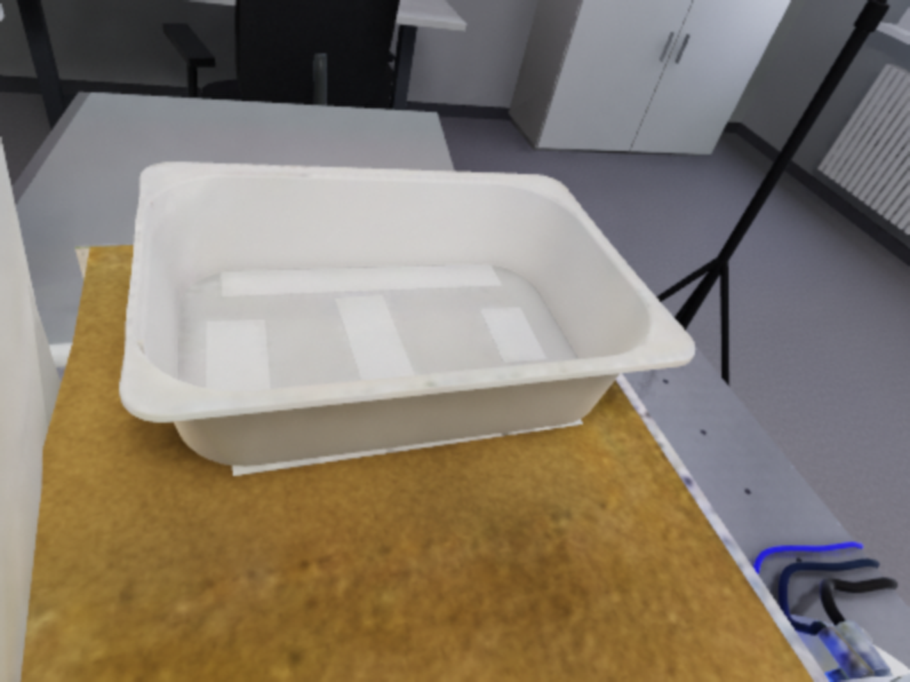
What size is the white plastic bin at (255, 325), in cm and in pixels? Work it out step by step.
Physical span ~ 42.0 cm
Edges: (126, 315), (689, 334)
Apparent span = sqrt((689 - 126)**2 + (334 - 315)**2) = 563 px
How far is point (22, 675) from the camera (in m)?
0.325
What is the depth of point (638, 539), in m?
0.464
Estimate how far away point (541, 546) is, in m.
0.443
